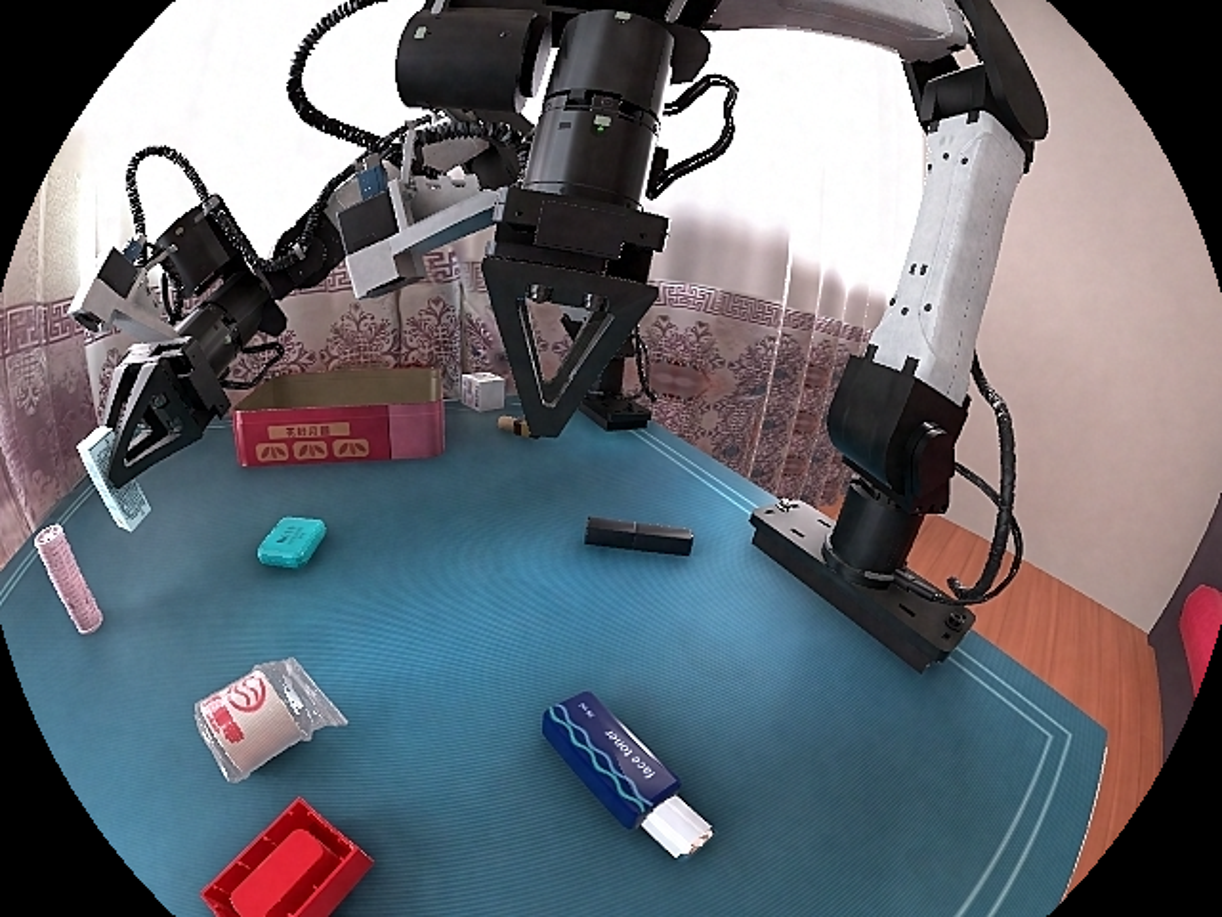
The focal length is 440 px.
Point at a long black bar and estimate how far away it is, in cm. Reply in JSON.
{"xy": [676, 539], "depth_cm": 32.1}
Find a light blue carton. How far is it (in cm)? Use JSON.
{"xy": [126, 505], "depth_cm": 15.5}
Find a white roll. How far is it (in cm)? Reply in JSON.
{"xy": [252, 732], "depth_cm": 10.7}
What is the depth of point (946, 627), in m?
0.213
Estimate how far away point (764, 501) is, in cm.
43.0
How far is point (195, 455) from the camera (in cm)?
35.2
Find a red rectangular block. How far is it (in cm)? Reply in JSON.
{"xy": [298, 837], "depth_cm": 8.1}
